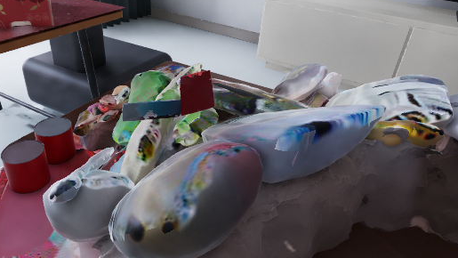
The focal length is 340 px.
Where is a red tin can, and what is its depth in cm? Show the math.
Position in the image: (28, 176)
Endpoints: (20, 140), (31, 193)
Apparent size = √((31 - 20)² + (193 - 140)²) = 54 px
Real size ≈ 9.5 cm
Distance from the camera = focal length · real size / apparent size = 340 · 9.5 / 54 = 59.8 cm
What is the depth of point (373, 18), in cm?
160.7
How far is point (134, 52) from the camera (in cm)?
148.5
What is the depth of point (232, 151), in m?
0.386
